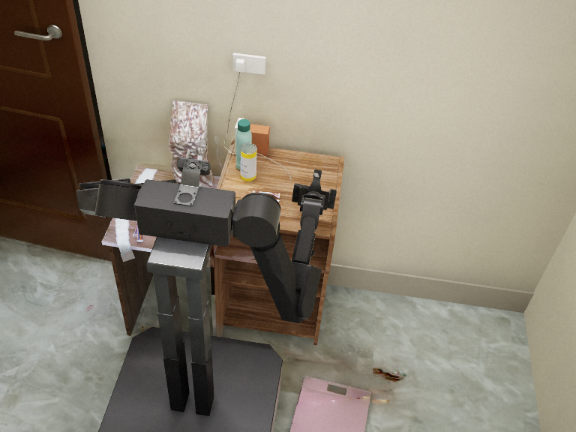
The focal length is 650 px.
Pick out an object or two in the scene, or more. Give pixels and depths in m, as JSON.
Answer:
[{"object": "teal bottle", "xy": [240, 141], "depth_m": 2.344}]

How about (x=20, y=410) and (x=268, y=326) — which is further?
(x=268, y=326)

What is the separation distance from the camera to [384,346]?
2.915m

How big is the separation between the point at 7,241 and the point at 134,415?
4.382 feet

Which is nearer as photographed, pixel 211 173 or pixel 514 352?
pixel 211 173

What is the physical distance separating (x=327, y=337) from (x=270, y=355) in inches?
17.17

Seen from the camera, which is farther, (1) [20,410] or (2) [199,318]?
(1) [20,410]

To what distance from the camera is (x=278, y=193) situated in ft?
7.752

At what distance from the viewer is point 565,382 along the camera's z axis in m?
2.494

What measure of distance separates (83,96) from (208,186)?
583 millimetres

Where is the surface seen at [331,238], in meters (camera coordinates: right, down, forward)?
(0.152, 0.079, 2.249)

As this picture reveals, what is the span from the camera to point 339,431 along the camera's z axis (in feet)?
8.532

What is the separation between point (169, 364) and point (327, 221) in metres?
0.722

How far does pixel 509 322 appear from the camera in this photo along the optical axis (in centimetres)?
304.9

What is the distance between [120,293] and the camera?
266.2 centimetres

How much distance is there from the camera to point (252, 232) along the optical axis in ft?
5.938

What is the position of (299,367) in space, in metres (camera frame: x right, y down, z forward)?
(0.050, 0.654, 2.819)

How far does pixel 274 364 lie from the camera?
2.542m
